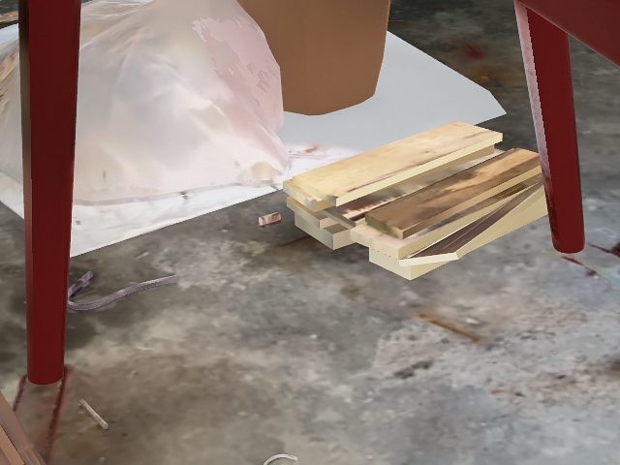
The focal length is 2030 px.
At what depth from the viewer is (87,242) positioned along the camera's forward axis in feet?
5.63

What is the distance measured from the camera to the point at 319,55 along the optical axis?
1892 millimetres

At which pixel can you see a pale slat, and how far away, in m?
(325, 179), 1.696 m

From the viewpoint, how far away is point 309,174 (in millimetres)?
1705

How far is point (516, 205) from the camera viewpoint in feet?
5.47

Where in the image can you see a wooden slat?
(412,245)

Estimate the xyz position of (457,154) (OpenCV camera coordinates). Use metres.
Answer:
(0.127, -0.067, 1.742)

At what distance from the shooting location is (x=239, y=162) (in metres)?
1.81

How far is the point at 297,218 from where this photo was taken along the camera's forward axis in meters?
1.73

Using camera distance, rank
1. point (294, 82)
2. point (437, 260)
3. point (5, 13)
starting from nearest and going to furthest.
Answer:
point (437, 260), point (294, 82), point (5, 13)

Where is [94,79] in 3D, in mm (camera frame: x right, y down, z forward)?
(-193, -136, 1813)

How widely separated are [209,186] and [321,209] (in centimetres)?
15.8

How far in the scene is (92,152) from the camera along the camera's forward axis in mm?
1781

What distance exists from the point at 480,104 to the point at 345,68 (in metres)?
0.14

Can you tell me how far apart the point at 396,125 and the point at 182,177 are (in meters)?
0.23

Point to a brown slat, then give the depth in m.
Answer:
[491,172], 1.723 m

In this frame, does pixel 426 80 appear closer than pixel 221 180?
No

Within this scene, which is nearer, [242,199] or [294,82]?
[242,199]

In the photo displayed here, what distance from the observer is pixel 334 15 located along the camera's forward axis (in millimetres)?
1876

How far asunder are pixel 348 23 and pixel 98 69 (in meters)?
0.24
